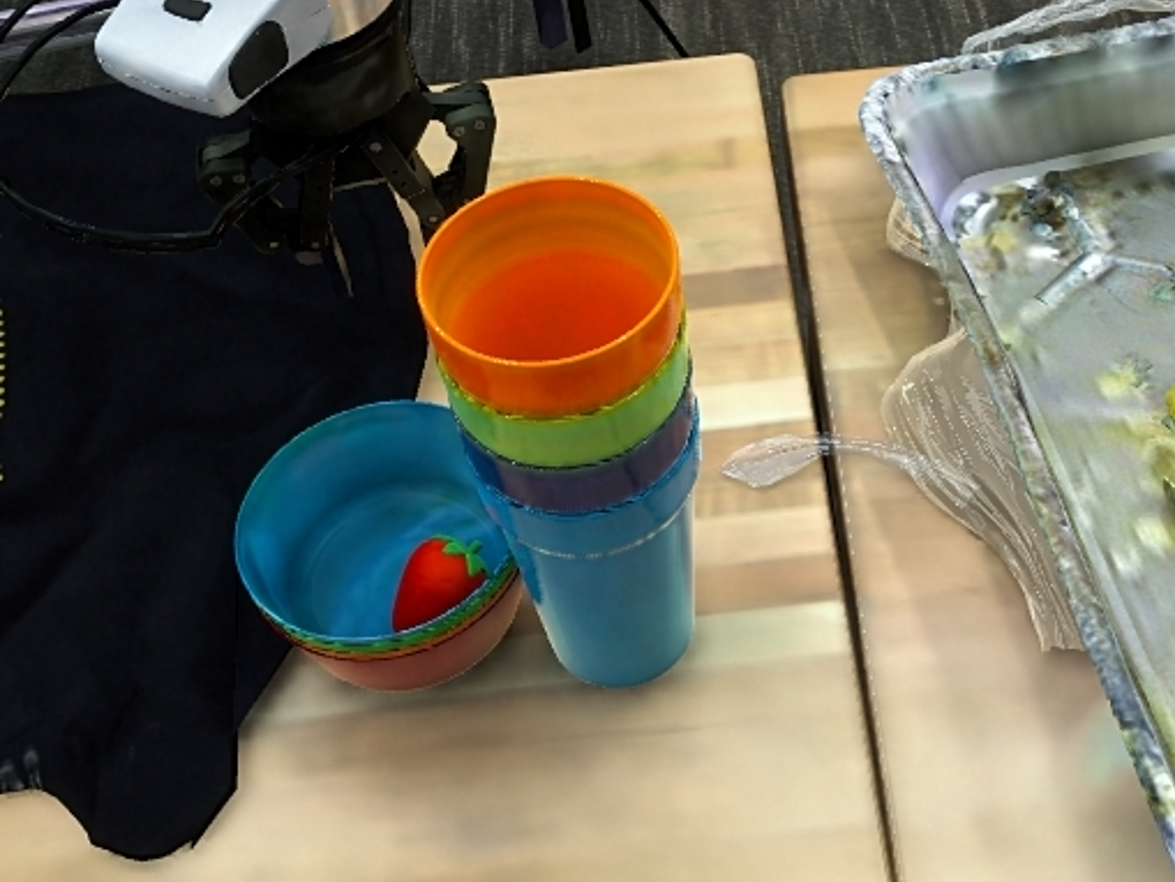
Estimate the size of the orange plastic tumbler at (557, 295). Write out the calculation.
Real size: about 8.9 cm
Edge pixels: (432, 337), (678, 255)
Size in pixels = sqrt((678 - 432)^2 + (337 - 255)^2) = 259 px
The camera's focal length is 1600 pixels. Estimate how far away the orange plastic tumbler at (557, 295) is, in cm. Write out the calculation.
Distance from the camera = focal length * real size / size in pixels = 1600 * 8.9 / 259 = 55.0 cm
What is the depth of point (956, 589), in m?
0.711
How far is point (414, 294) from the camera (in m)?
0.841
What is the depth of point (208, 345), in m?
0.820
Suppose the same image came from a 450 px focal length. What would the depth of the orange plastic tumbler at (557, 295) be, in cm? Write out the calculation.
Distance from the camera = focal length * real size / size in pixels = 450 * 8.9 / 259 = 15.5 cm
